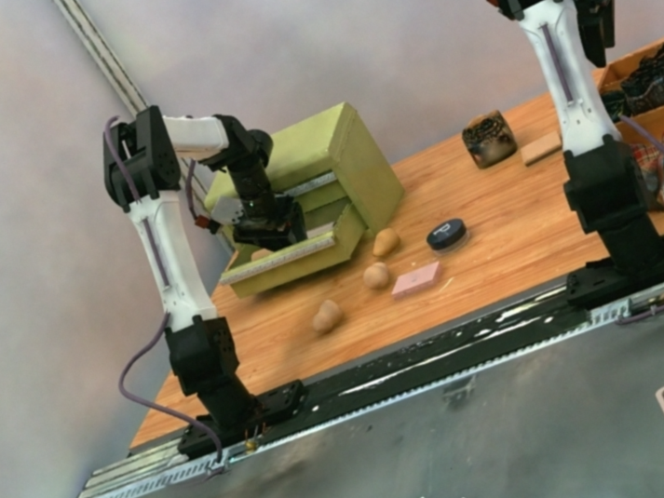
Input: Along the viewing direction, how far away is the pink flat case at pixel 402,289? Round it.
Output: 6 ft
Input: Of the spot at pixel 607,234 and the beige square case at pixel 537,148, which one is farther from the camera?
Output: The beige square case at pixel 537,148
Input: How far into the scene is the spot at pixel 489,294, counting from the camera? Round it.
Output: 6 ft
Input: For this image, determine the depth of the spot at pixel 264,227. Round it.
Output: 7 ft
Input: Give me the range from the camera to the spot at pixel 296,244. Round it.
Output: 7 ft
